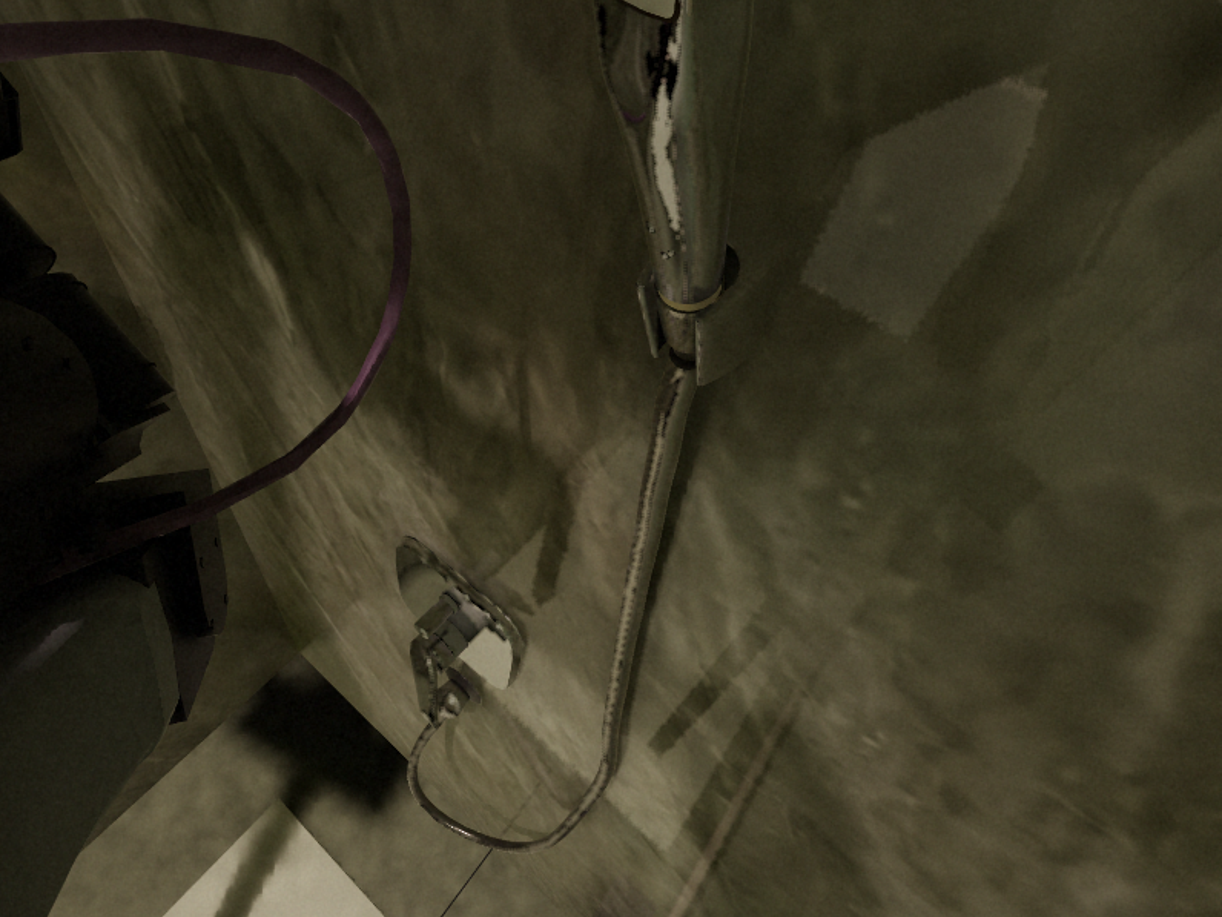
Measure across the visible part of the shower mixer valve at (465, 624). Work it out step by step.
Real size ~ 16.2 cm
Opposite edges: (396, 563), (517, 669)
Apparent size = sqrt((517 - 396)**2 + (669 - 563)**2) = 161 px
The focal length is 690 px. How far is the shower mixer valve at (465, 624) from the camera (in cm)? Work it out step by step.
Depth = focal length * real size / apparent size = 690 * 16.2 / 161 = 69.4 cm
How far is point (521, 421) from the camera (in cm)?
41.4
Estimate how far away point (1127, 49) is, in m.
0.156
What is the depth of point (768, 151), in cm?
22.3
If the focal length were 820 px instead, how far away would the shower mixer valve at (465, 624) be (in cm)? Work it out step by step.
Depth = focal length * real size / apparent size = 820 * 16.2 / 161 = 82.5 cm
